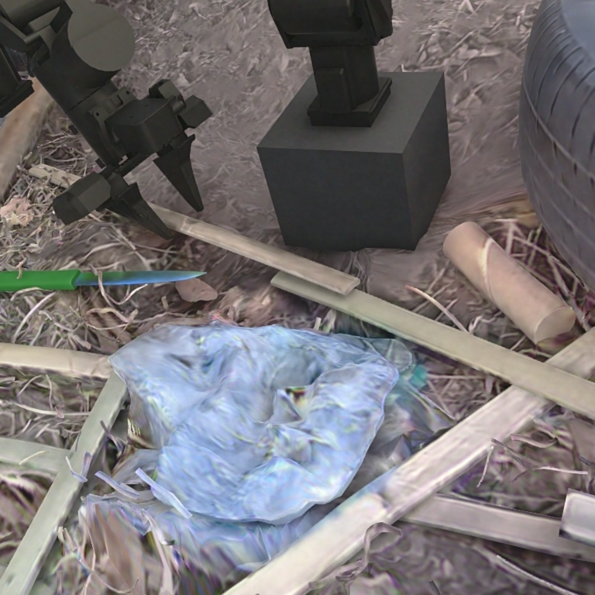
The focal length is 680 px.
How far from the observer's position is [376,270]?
24.72 inches

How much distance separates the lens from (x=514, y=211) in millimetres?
635

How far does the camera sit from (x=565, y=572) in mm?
410

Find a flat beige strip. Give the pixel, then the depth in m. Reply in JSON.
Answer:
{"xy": [245, 243], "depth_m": 0.671}

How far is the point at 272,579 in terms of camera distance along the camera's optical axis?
42.1 centimetres

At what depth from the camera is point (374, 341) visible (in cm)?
58.2

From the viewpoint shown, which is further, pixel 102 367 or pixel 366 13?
pixel 102 367

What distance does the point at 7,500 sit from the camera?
513 millimetres

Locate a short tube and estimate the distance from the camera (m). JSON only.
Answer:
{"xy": [529, 304], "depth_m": 0.528}

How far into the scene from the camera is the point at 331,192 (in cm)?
63.1

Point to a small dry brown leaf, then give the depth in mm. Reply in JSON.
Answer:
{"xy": [186, 289], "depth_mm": 682}

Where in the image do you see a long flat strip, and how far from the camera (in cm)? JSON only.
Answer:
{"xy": [485, 357], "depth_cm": 51.9}

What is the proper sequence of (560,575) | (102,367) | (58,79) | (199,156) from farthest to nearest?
1. (199,156)
2. (58,79)
3. (102,367)
4. (560,575)

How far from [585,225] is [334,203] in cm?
23.5

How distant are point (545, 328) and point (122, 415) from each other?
0.343 m

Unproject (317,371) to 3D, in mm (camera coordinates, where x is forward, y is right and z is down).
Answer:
(527, 15, 57)

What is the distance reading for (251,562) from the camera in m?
0.438

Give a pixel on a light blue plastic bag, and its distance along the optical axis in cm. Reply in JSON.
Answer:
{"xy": [295, 407], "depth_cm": 49.5}

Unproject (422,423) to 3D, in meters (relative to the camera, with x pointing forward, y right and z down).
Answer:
(0.513, 0.095, 0.095)

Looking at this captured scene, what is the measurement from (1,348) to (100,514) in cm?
24.0

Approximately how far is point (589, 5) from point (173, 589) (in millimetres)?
512

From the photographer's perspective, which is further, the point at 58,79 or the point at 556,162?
the point at 58,79
